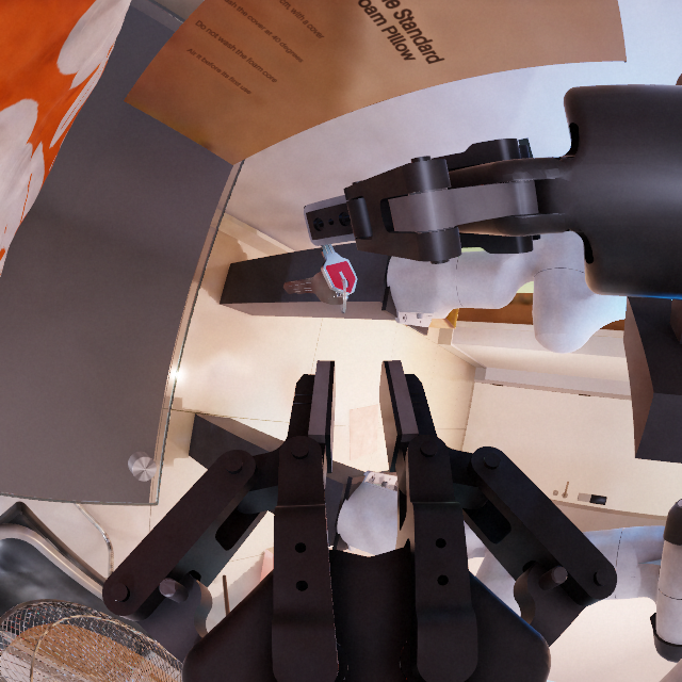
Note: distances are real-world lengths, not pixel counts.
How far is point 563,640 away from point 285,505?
1407 mm

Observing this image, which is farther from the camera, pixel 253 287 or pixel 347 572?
pixel 253 287

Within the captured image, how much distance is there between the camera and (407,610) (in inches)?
2.26

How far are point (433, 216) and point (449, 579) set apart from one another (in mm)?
81

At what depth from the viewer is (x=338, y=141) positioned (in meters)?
0.546

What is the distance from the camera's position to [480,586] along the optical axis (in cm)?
6.1

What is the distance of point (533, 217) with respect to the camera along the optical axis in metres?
0.076

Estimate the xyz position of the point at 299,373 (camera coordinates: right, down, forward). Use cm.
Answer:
(-16.4, 13.0, 135.6)

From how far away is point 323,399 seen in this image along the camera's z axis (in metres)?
0.110

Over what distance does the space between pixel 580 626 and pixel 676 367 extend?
1493mm

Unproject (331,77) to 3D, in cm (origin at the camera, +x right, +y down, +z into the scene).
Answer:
(-0.7, -21.6, 22.3)

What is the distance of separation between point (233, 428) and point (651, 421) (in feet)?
3.198

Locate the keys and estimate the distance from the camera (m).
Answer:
[330, 286], 0.170 m

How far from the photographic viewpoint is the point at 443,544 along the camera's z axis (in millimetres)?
66

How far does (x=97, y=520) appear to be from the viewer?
73.2 centimetres

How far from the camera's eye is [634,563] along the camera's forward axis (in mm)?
256

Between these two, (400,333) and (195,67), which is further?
(400,333)

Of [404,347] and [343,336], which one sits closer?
[343,336]
